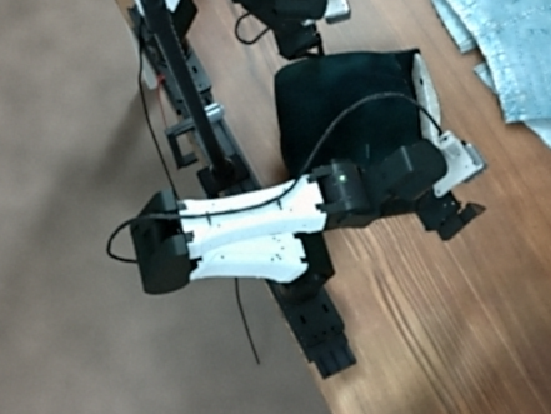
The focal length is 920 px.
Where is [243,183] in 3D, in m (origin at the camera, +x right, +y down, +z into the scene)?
(-0.056, -0.041, 1.573)

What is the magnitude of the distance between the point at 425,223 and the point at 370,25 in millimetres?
549

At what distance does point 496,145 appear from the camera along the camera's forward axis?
1597mm

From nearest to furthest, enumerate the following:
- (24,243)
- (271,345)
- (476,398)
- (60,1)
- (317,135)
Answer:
1. (476,398)
2. (317,135)
3. (271,345)
4. (24,243)
5. (60,1)

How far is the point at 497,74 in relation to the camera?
1615 millimetres

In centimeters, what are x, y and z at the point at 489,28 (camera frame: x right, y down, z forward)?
(38.2, -31.9, 165.1)

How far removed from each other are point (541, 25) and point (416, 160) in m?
0.642

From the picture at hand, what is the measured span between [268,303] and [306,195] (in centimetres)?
114.7

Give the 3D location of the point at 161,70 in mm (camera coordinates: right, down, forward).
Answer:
(-203, -243, 1639)

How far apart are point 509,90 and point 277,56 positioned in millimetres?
418

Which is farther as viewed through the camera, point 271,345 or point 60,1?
point 60,1

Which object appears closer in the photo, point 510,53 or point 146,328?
point 510,53

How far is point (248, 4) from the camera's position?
1381 mm

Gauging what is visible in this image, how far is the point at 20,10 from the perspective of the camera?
267.7 cm

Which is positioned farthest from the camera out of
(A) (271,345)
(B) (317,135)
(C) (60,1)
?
(C) (60,1)

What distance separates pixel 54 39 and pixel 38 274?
713 mm

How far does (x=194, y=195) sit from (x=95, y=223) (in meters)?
0.268

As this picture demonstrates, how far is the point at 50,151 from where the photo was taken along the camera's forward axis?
8.149 ft

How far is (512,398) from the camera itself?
1.421m

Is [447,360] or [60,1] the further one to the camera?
[60,1]

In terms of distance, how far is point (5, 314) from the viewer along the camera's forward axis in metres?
2.303

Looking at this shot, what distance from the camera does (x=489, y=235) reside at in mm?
1531

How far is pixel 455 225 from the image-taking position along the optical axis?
1282mm
